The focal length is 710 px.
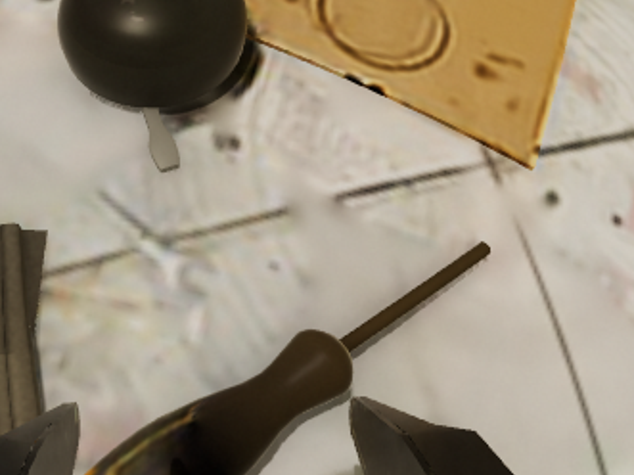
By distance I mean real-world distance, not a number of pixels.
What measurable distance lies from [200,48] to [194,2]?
1.8 cm

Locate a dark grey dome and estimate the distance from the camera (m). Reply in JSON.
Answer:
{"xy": [123, 33], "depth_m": 0.252}

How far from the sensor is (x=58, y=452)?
10.6cm

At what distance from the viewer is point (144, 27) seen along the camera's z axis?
0.830 ft

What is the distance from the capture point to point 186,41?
0.846ft

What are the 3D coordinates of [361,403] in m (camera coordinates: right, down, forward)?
(0.009, 0.030, 0.129)

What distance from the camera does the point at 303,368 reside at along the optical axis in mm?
231

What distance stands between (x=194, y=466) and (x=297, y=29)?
191 mm

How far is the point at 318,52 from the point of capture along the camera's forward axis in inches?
11.85

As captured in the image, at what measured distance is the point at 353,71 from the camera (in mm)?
300

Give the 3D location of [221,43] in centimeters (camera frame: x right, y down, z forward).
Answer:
(-3.5, -7.6, 26.7)

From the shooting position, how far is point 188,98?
0.279m

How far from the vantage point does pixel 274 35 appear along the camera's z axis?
0.301 metres
